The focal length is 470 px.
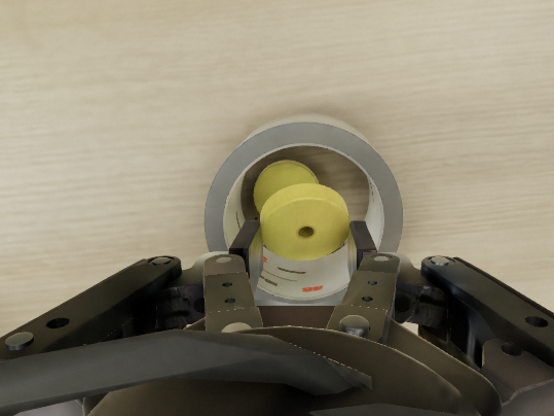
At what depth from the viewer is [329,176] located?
0.26 metres

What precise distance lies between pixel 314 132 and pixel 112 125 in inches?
4.68

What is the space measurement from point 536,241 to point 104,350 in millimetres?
274

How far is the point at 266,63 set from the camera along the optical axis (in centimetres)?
24.6

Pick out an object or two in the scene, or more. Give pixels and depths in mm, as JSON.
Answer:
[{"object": "yellow ring", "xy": [297, 210], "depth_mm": 182}]

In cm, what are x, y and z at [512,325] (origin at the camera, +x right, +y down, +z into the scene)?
(5.7, 2.9, 10.9)

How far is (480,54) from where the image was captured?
236 mm

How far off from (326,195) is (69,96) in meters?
0.16

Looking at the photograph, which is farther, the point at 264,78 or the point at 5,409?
the point at 264,78

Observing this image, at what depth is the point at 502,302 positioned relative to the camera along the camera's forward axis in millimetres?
119

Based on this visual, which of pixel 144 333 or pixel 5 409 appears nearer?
pixel 5 409

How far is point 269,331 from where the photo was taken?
0.215 feet

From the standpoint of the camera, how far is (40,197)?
27.6 cm

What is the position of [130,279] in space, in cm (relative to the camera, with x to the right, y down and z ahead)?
(-4.2, 2.1, 14.1)

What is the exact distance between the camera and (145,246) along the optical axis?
28.0cm

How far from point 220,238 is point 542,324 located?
14.6cm

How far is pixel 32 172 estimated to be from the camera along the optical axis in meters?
0.27

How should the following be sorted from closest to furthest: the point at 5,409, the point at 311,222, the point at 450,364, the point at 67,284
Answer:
1. the point at 5,409
2. the point at 450,364
3. the point at 311,222
4. the point at 67,284
